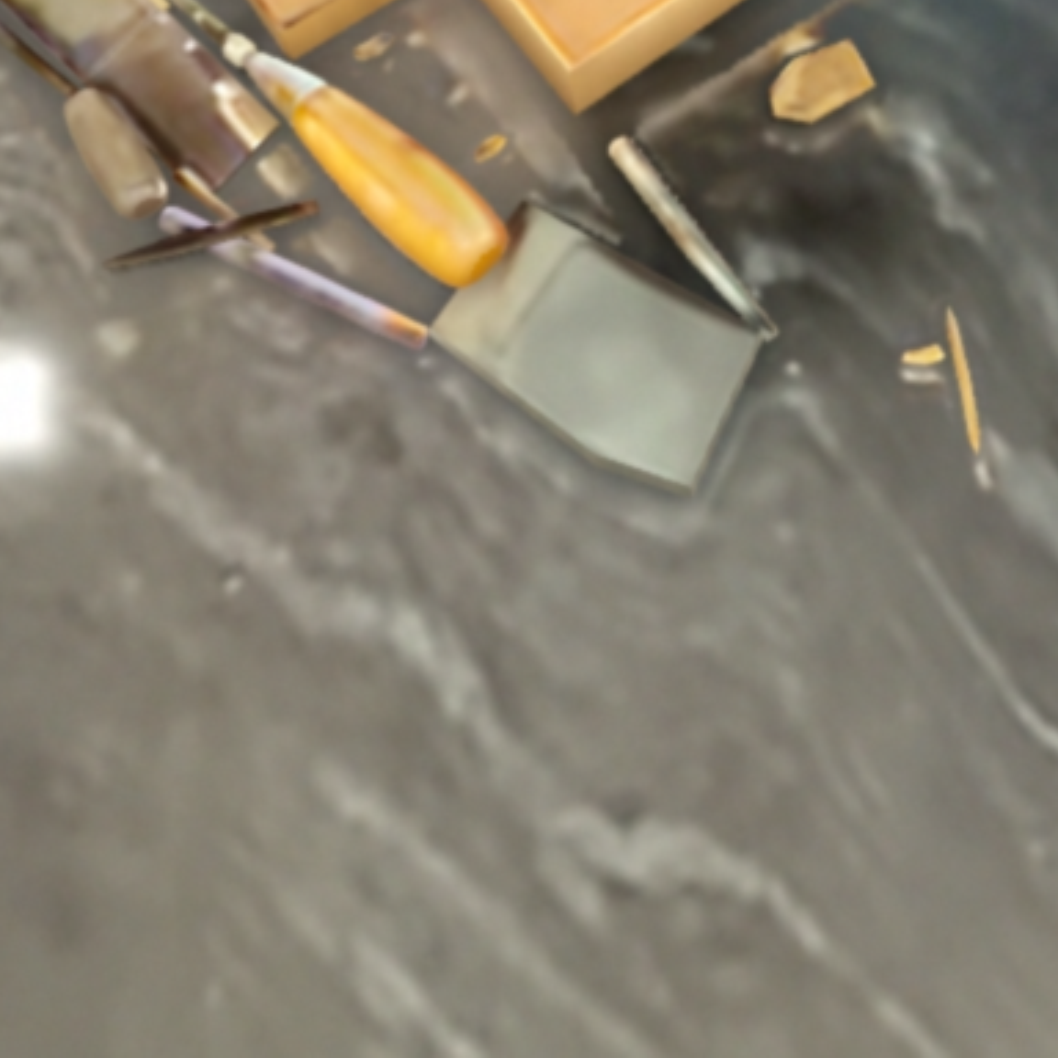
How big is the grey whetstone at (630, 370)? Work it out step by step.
Real size ≈ 9.8 cm
Endpoints: (471, 284), (724, 422)
Apparent size = √((724 - 471)² + (422 - 284)²) = 288 px
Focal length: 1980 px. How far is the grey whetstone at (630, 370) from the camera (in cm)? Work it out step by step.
Distance = focal length × real size / apparent size = 1980 × 9.8 / 288 = 67.4 cm
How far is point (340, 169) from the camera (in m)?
0.671
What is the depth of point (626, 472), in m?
0.657
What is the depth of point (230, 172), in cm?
69.2
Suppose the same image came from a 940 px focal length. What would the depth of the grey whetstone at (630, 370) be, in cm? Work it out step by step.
Distance = focal length × real size / apparent size = 940 × 9.8 / 288 = 32.0 cm
